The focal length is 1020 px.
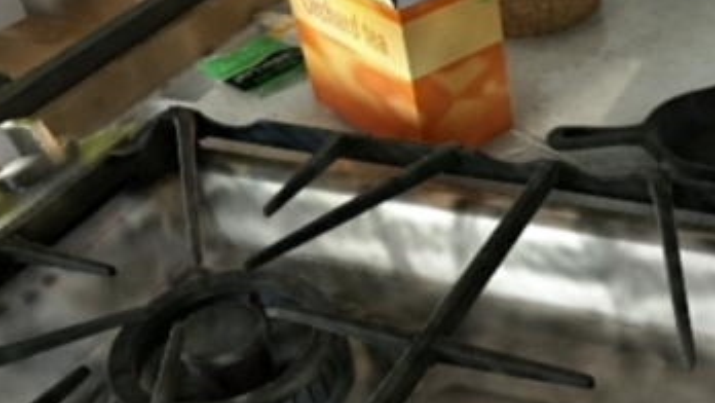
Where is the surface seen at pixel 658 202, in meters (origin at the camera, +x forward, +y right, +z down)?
(0.472, 0.142, 0.000)

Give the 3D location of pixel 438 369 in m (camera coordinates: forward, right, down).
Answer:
(0.522, 0.041, 0.086)

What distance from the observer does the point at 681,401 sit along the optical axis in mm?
466

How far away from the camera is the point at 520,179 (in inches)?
21.18

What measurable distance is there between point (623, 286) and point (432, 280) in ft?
0.366

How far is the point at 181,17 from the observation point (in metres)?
1.073

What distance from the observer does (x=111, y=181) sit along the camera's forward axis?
61.3 centimetres

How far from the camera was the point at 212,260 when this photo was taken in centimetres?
64.1

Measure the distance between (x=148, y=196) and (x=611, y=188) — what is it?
0.282 metres

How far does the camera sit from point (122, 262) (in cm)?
61.4

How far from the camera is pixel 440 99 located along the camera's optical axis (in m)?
0.598

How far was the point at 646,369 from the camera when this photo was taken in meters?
0.489

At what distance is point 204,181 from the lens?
65.4 cm

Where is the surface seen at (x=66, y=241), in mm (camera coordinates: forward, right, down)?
(608, -160, 23)

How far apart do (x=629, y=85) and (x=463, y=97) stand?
4.99 inches
